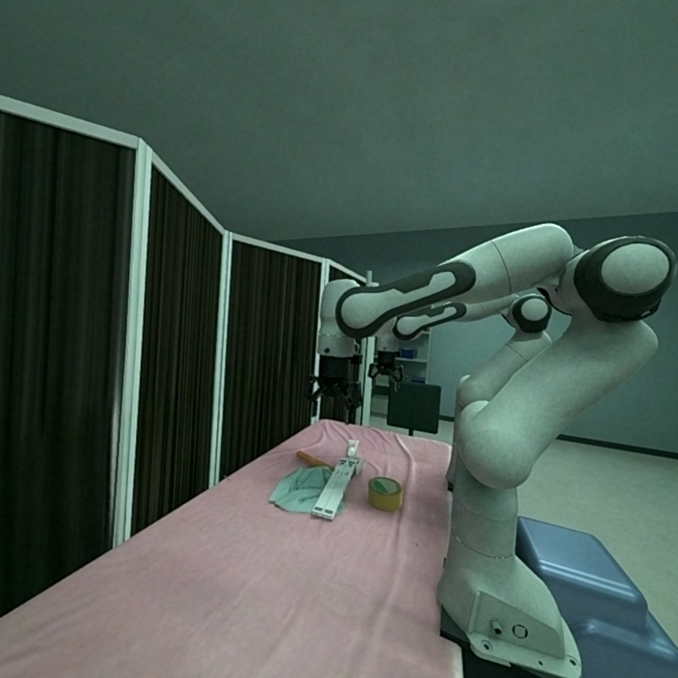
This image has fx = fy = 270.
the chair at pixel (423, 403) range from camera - 1973 mm
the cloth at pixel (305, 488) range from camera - 839 mm
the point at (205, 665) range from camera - 406 mm
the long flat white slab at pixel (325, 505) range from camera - 768 mm
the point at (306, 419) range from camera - 1790 mm
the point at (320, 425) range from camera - 1497 mm
